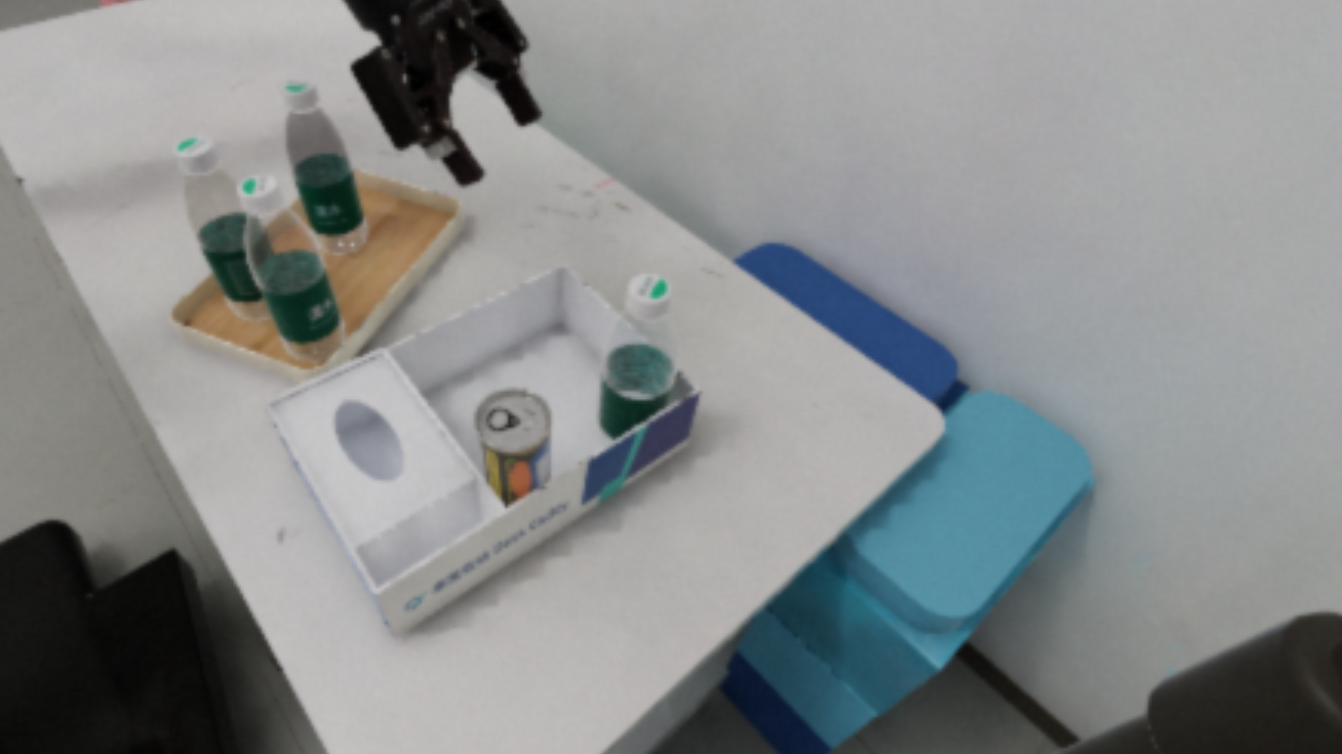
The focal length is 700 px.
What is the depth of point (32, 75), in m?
1.041
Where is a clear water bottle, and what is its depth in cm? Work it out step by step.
Pixel: (343, 220)
Opposite edges: (306, 110), (342, 254)
Span in pixels = sqrt((342 - 306)^2 + (254 - 110)^2) = 148 px
Physical span: about 16.0 cm
Depth = focal length * physical span / span in pixels = 700 * 16.0 / 148 = 75.7 cm
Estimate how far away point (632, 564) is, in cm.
57.0
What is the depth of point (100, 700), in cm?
87.0
